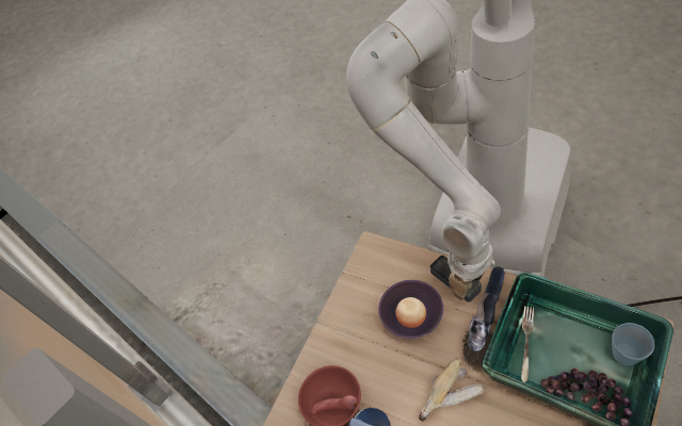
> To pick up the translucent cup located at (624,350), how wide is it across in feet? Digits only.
0.3
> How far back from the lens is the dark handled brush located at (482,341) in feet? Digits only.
4.5
